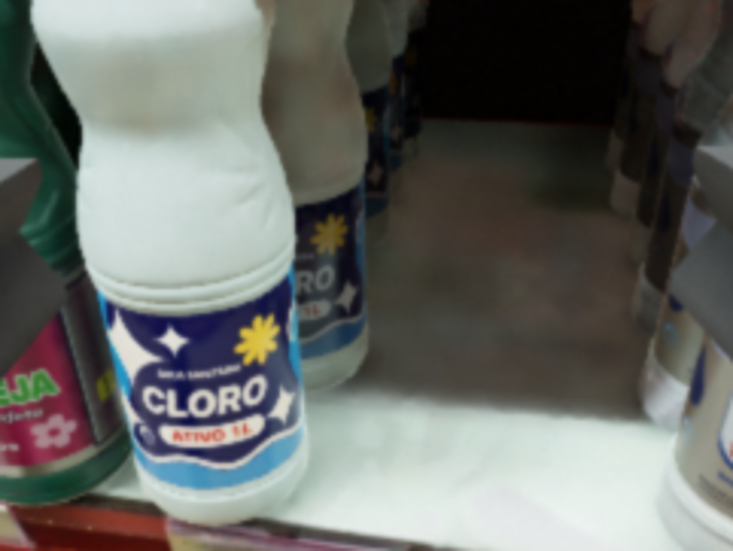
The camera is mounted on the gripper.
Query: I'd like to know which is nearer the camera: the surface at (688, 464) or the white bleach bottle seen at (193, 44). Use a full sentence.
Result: The white bleach bottle seen at (193, 44) is nearer the lens.
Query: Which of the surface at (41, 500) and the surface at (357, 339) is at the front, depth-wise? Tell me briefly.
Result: It looks like the surface at (41, 500) is nearer.
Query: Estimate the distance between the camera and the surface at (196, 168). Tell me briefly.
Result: Close to 0.26 metres.
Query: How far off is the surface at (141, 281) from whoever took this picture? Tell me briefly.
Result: Its depth is about 0.27 metres.
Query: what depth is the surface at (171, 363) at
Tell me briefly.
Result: Roughly 0.28 metres from the viewpoint.
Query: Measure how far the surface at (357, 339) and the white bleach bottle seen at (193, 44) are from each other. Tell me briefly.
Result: About 0.20 metres.
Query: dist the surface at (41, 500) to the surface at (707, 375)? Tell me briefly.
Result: 0.28 metres
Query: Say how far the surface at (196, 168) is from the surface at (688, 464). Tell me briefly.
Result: roughly 0.21 metres
